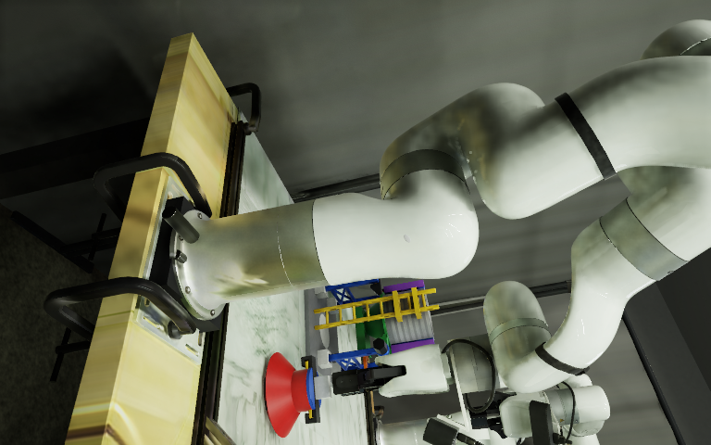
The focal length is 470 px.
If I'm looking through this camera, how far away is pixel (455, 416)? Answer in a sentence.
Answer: The distance from the camera to pixel (455, 416) comes out to 1349 millimeters.
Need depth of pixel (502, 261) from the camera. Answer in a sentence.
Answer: The camera sees pixel (502, 261) at a depth of 1648 millimeters.
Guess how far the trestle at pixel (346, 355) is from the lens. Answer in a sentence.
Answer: The z-distance from the camera to the trestle at pixel (346, 355) is 957 millimeters.
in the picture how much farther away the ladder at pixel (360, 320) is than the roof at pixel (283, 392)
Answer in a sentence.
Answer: Taking the roof at pixel (283, 392) as the reference, the ladder at pixel (360, 320) is farther away by 264 millimeters.
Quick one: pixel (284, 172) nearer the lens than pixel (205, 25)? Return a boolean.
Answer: false
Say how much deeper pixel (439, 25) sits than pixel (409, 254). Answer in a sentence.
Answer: The front-to-back separation from pixel (409, 254) back to pixel (439, 25) is 421 millimeters.
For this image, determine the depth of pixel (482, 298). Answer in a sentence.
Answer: In camera coordinates, pixel (482, 298) has a depth of 1830 millimeters.
